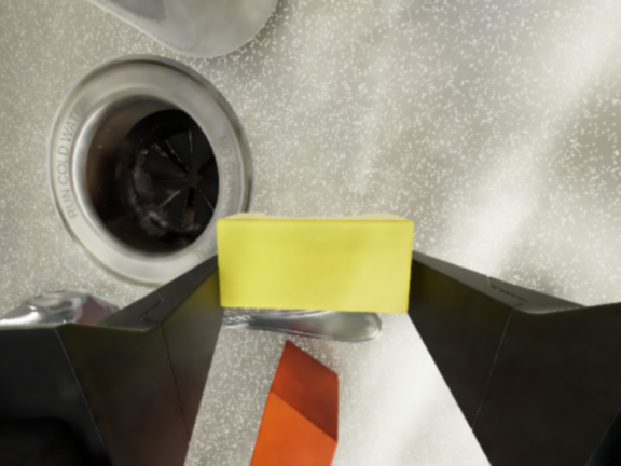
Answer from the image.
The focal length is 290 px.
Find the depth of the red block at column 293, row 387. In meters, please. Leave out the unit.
0.13
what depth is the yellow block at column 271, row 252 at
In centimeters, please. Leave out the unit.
9
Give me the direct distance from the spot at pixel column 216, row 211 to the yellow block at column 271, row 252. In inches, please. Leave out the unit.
3
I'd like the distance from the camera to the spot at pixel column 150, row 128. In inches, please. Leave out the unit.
7
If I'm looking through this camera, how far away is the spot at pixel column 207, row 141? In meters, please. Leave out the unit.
0.19
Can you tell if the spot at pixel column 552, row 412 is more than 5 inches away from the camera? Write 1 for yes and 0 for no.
0
